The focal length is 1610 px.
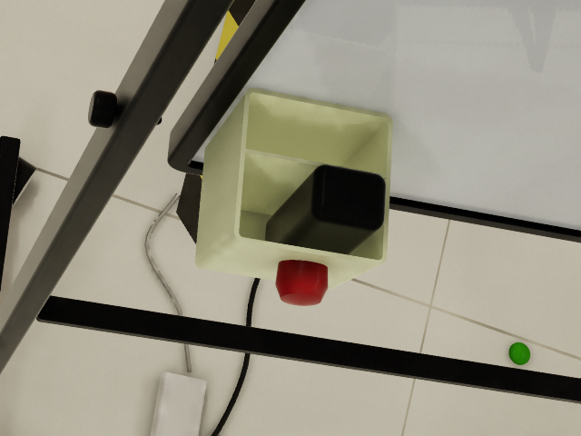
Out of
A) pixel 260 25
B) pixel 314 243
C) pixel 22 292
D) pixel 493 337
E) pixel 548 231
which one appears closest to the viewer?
pixel 260 25

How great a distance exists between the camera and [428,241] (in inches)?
84.69

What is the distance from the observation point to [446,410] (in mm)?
2083

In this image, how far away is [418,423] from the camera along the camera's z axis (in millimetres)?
2065

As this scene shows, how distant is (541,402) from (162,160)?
0.591 metres

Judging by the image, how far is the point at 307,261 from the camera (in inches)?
40.14

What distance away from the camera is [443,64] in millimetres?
976

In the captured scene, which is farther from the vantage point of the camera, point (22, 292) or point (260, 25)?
point (22, 292)

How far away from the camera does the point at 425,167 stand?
3.703 ft

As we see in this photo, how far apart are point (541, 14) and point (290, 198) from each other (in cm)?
22.2

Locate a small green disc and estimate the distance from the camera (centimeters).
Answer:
(518,352), 213.0 centimeters

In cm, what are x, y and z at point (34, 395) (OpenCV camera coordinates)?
(-30.5, 21.2, 192.5)

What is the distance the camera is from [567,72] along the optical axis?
97.5 centimetres

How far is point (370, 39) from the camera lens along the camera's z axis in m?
0.951

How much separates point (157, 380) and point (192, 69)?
42.1 cm

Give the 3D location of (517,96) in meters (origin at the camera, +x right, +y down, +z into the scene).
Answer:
(0.143, -0.076, 1.012)

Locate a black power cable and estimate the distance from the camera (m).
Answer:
[246, 365], 2.010 m

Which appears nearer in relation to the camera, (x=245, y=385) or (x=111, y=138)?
(x=111, y=138)

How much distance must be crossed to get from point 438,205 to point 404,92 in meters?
0.194
